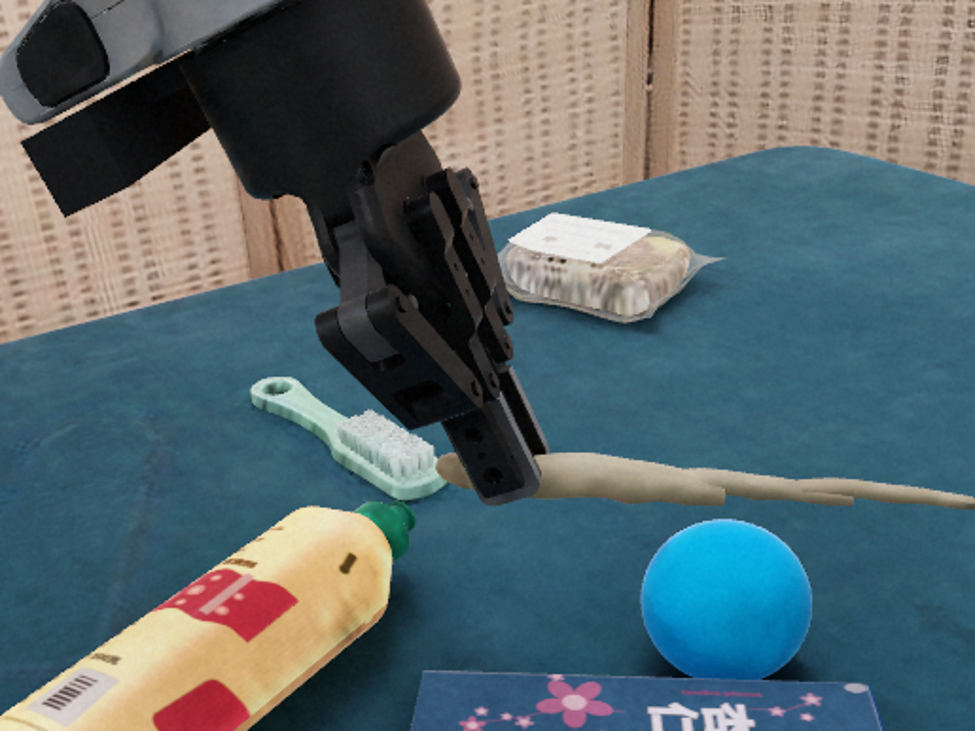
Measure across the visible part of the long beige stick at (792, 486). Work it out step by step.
True size ≈ 13.1 cm
Opposite edges: (541, 475), (951, 493)
Size in the image = √((951 − 541)² + (493 − 475)²) = 410 px
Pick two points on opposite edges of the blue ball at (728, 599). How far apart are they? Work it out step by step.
True size ≈ 6.1 cm
Opposite edges: (641, 599), (811, 599)
Size in the image = 811 − 641 = 170 px
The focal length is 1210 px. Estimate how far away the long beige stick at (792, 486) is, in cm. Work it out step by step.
Depth = focal length × true size ÷ size in the image = 1210 × 13.1 ÷ 410 = 38.7 cm
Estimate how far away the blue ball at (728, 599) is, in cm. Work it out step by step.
Depth = focal length × true size ÷ size in the image = 1210 × 6.1 ÷ 170 = 43.4 cm
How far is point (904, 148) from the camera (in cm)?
108.8
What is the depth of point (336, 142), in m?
0.340
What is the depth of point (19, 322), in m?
1.061
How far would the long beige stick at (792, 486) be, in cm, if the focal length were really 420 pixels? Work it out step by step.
Depth = focal length × true size ÷ size in the image = 420 × 13.1 ÷ 410 = 13.4 cm
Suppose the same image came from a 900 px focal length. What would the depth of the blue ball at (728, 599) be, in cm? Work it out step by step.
Depth = focal length × true size ÷ size in the image = 900 × 6.1 ÷ 170 = 32.3 cm
